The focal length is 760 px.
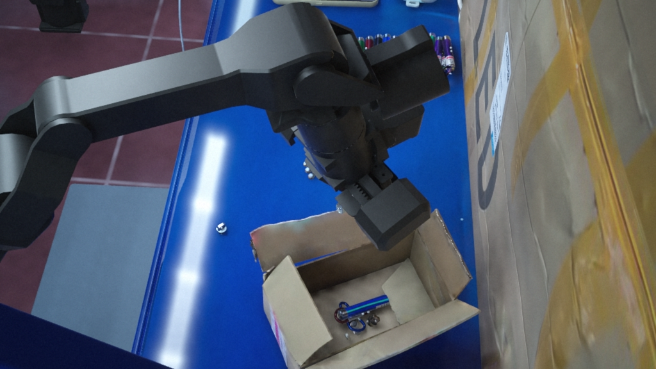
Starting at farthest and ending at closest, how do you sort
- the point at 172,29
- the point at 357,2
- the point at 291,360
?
the point at 172,29
the point at 357,2
the point at 291,360

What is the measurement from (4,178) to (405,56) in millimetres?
323

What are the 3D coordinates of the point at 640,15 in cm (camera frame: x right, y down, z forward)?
(19.3, -10.4, 46.6)

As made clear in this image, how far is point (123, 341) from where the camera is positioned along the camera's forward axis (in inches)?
50.50

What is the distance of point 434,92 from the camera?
62.3 centimetres

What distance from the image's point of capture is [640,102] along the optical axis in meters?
0.458

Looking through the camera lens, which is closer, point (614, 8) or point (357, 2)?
point (614, 8)

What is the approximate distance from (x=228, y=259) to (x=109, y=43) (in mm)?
1722

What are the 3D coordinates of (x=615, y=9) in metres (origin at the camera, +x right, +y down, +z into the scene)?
(0.194, -0.118, 0.509)

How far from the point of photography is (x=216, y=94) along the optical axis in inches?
22.10

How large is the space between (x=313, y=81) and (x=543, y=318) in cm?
27.1

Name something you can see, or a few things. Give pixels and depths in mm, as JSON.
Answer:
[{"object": "blue laser pointer", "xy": [379, 301], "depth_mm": 882}, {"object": "purple cylinder", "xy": [447, 49], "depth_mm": 1137}]

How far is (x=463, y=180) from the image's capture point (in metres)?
1.017

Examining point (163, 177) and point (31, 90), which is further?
point (31, 90)

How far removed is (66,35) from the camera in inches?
97.27

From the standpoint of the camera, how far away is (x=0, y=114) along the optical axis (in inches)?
88.71

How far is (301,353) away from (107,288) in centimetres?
66.6

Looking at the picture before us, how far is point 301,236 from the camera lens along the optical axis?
2.773 ft
